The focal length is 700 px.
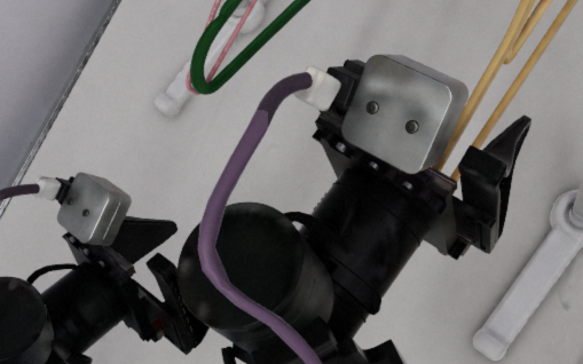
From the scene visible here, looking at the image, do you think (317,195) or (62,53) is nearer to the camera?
(317,195)

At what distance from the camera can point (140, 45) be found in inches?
40.30

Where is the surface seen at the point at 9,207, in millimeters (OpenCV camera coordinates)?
(-404, 37, 987)

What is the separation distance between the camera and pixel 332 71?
0.307m

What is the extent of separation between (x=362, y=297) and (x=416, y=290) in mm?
467

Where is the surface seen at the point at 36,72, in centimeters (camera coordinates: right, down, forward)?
(-39.0, -16.7, 104.4)

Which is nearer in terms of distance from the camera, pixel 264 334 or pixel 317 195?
pixel 264 334

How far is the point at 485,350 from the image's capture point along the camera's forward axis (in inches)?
29.49

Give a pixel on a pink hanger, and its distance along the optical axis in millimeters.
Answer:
(210, 20), 554 millimeters

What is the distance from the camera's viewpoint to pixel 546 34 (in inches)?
20.17

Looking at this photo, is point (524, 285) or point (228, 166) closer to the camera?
point (228, 166)

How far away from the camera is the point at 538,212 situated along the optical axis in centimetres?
80.1

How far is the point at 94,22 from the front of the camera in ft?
3.691

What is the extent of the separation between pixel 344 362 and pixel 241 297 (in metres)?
0.096

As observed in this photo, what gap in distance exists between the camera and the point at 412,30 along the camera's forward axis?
917mm

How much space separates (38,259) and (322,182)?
40.5 centimetres

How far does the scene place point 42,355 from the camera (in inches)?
18.72

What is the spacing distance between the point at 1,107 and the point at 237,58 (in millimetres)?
574
